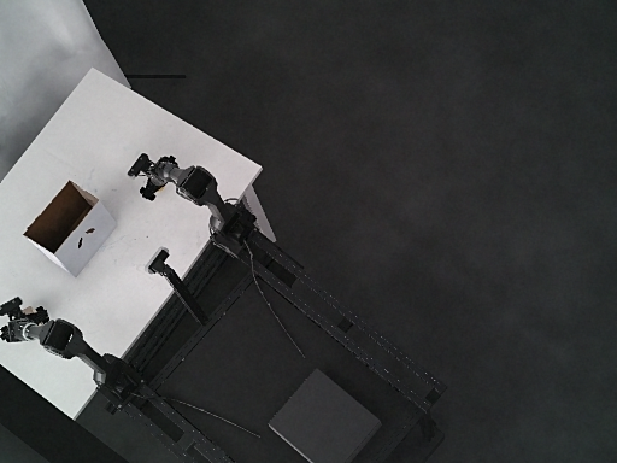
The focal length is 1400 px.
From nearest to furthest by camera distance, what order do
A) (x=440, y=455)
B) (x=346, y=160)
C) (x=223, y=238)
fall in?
(x=223, y=238) → (x=440, y=455) → (x=346, y=160)

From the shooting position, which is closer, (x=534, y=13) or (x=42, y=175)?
(x=42, y=175)

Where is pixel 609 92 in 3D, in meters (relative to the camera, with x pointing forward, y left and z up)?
(5.353, -1.148, 0.532)

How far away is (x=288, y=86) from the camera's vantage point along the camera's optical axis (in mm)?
5523

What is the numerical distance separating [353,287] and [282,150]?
2.056 ft

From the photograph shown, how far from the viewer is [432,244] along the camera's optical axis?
524.3cm

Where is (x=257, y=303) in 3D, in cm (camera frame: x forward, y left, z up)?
(448.3, 16.4, -22.9)

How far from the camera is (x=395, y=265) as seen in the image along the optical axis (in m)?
5.232

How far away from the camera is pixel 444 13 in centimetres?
554.3

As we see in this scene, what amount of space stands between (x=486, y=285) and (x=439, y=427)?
0.557m

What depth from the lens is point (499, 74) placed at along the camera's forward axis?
5431mm

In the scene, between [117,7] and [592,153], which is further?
[117,7]

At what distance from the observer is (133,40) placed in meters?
5.672

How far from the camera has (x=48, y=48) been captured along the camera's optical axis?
4.811 metres

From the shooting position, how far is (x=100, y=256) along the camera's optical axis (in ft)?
15.021

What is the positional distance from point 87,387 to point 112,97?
1.004m

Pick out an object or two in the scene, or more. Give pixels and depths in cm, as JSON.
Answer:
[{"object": "cardboard box", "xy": [86, 226], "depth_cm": 442.4}]

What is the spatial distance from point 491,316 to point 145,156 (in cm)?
146.7
